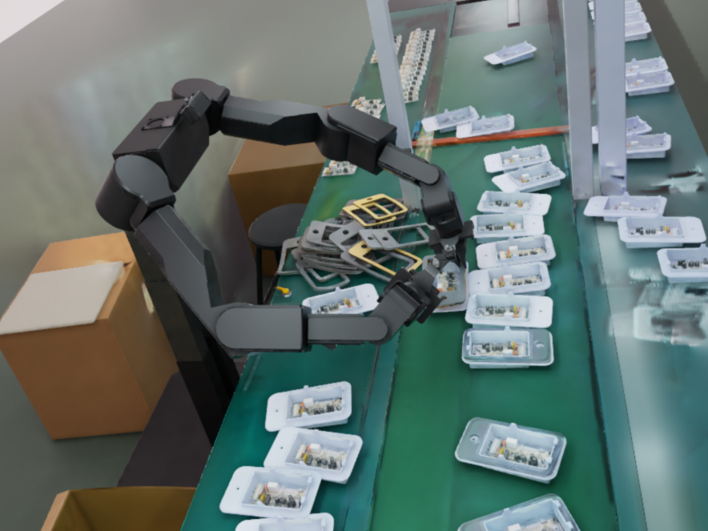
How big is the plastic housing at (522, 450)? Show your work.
Real span ≈ 17.4 cm
Edges: (463, 435), (561, 460)
Apparent span = √((561 − 463)² + (460 − 435)²) = 101 px
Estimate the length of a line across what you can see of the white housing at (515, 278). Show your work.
Real span ≈ 17.9 cm
Edges: (468, 278), (549, 278)
Apparent span = 549 − 468 = 81 px
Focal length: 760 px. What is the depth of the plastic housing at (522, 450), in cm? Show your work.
Distance from the camera = focal length × real span / apparent span = 760 × 17.4 / 101 = 130.9 cm
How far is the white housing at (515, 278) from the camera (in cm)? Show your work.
Distance from the camera = focal length × real span / apparent span = 760 × 17.9 / 81 = 168.0 cm
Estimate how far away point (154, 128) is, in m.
1.655
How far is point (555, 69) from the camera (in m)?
2.667
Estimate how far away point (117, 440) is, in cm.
266.7
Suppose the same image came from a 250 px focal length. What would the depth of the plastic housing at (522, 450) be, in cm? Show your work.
Distance from the camera = focal length × real span / apparent span = 250 × 17.4 / 101 = 43.1 cm
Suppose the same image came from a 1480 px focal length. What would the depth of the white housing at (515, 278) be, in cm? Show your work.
Distance from the camera = focal length × real span / apparent span = 1480 × 17.9 / 81 = 327.1 cm
